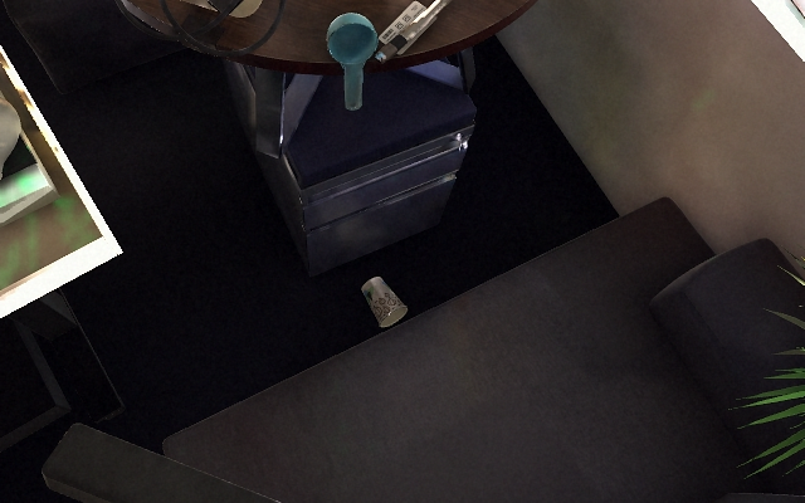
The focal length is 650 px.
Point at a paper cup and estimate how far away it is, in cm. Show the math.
Location: (383, 298)
Opposite edges: (373, 278), (396, 322)
Size in pixels = √((396 - 373)² + (322 - 278)²) = 50 px
Actual size ≈ 13.5 cm
Depth = focal length × actual size / size in pixels = 650 × 13.5 / 50 = 175.5 cm
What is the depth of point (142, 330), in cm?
168.2
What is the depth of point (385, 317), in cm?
166.9
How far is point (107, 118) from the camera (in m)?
1.896
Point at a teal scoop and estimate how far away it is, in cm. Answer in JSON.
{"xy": [357, 37], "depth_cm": 80.0}
